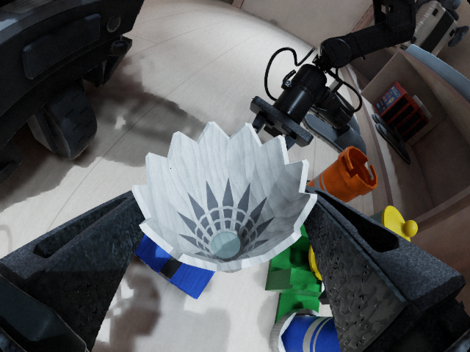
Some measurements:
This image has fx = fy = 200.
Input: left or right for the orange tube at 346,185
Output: Right, judging by the image.
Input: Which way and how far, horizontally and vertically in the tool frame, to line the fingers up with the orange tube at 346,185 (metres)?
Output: Move the gripper 0.175 metres right and 0.069 metres down.
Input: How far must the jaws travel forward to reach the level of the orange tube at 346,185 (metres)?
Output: 0.180 metres from the fingertips.
